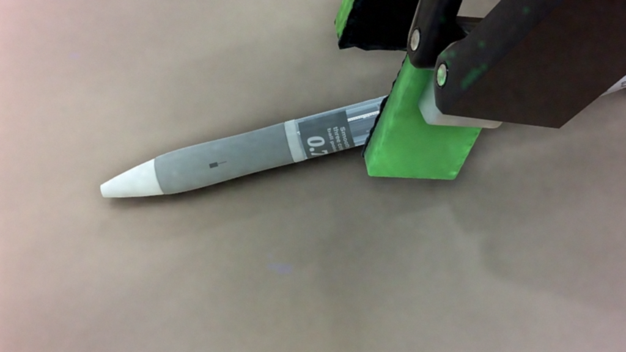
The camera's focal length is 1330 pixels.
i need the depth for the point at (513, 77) 249 millimetres
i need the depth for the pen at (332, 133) 334 millimetres
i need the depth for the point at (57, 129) 370 millimetres
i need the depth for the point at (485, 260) 311 millimetres
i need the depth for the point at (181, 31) 383 millimetres
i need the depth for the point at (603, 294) 298 millimetres
